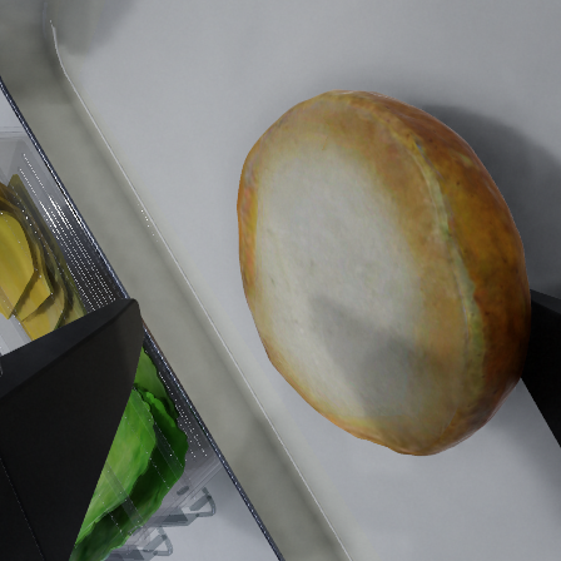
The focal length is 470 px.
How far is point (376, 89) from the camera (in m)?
0.129
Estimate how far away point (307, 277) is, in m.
0.131
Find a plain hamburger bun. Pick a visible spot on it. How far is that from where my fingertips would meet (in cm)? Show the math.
Where the fingertips would meet: at (323, 314), depth ≈ 11.3 cm
Plain hamburger bun: at (347, 321), depth ≈ 12.2 cm
Ahead = object depth - fingertip depth = 12.2 - 11.3 = 0.9 cm
Right of the fingertips ≈ 0.7 cm
Down from the fingertips ≈ 0.2 cm
Total distance = √(ahead² + right² + down²) = √(0.9² + 0.7² + 0.2²) = 1.2 cm
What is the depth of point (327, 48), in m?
0.133
